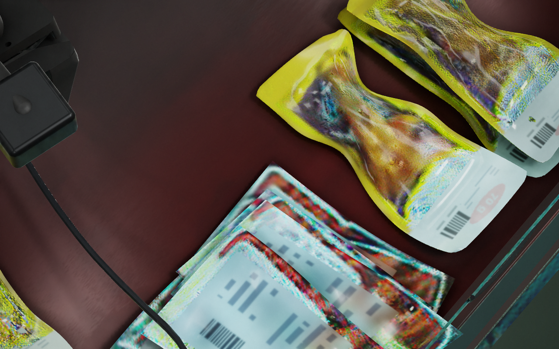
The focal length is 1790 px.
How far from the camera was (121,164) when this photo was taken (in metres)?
1.168

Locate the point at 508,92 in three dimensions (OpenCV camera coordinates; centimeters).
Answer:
(14.8, -5.3, 115.2)

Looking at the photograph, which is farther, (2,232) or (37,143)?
(2,232)

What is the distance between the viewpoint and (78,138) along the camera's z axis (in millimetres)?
1171

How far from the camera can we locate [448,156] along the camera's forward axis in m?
1.158

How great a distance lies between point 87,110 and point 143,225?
8.7 cm

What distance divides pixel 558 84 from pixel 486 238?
111 millimetres

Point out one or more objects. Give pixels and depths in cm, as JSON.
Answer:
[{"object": "black cable", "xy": [76, 235], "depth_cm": 110.9}, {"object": "yellow snack packet", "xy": [315, 87], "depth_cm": 117.8}]

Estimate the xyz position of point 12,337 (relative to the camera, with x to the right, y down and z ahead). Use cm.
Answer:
(-16.7, 10.2, 111.7)

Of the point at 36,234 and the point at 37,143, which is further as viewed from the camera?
the point at 36,234

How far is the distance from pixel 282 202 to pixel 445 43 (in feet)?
0.490

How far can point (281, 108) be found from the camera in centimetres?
117.9

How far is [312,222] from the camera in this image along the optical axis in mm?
1150

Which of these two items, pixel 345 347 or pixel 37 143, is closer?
pixel 37 143

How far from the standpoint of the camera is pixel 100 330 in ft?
3.720

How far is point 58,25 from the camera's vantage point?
3.919ft

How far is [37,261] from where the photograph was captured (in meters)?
1.145

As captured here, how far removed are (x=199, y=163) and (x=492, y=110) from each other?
19.4 cm
